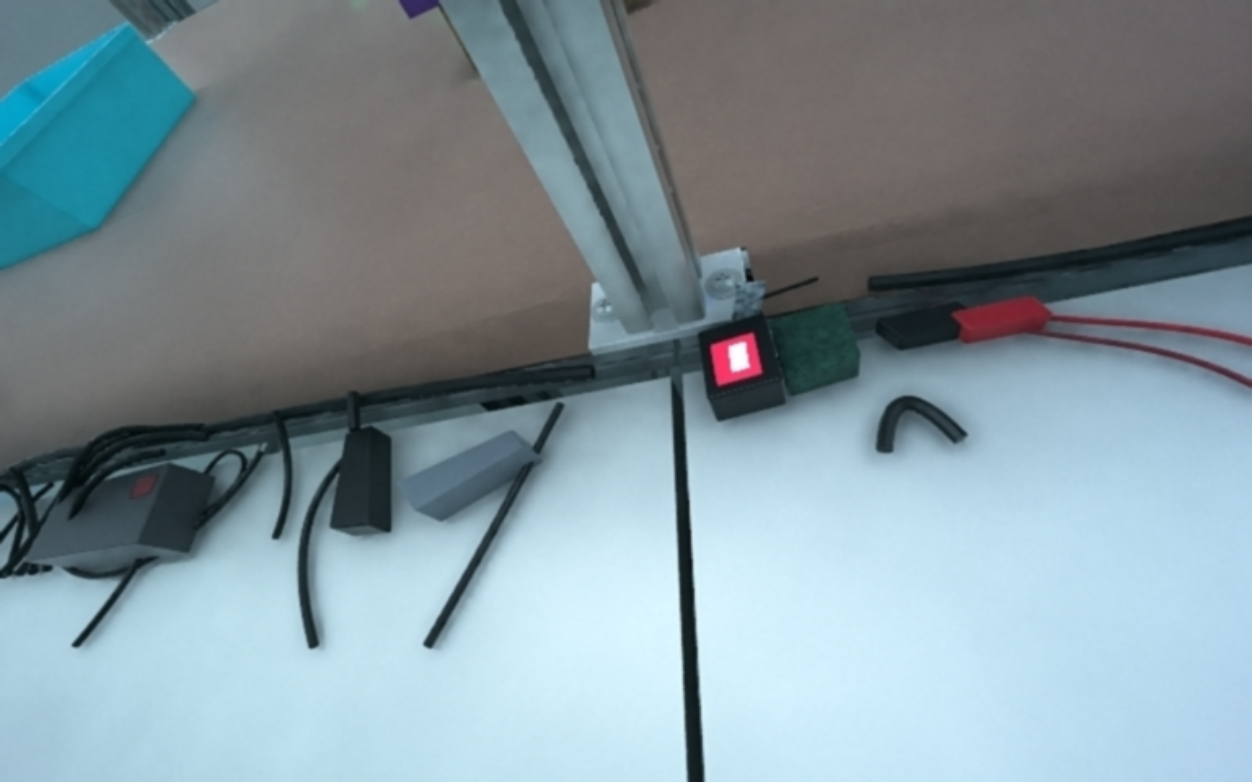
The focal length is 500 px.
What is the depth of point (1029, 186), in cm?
21.8
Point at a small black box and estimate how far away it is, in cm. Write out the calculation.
Location: (755, 375)
Endpoints: (704, 377), (853, 336)
Span in pixels = sqrt((853 - 704)^2 + (377 - 336)^2) = 155 px
Physical span ≈ 6.2 cm
Distance = focal length * physical span / span in pixels = 500 * 6.2 / 155 = 20.0 cm
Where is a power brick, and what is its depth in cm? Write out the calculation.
Location: (141, 522)
Endpoints: (114, 477), (126, 561)
Span in pixels = sqrt((126 - 114)^2 + (561 - 477)^2) = 85 px
Physical span ≈ 5.1 cm
Distance = focal length * physical span / span in pixels = 500 * 5.1 / 85 = 30.0 cm
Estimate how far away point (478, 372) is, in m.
0.275
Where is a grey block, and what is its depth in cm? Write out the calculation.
Location: (424, 491)
Endpoints: (410, 505), (533, 449)
Span in pixels = sqrt((533 - 410)^2 + (505 - 449)^2) = 135 px
Physical span ≈ 6.2 cm
Distance = focal length * physical span / span in pixels = 500 * 6.2 / 135 = 23.0 cm
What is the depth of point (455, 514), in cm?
24.7
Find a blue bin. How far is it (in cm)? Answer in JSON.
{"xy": [69, 150], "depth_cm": 60.1}
